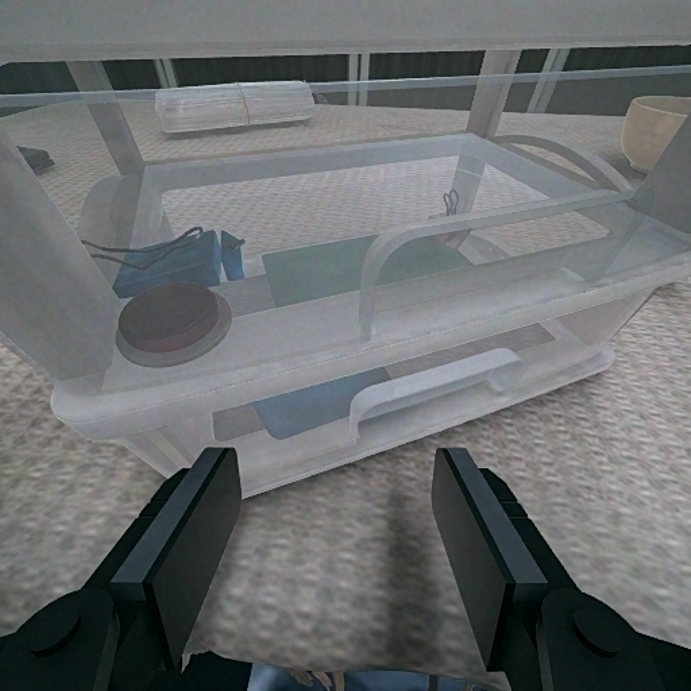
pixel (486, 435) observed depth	14 centimeters.
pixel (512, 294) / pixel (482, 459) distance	7 centimeters.
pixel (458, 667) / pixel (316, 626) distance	4 centimeters.
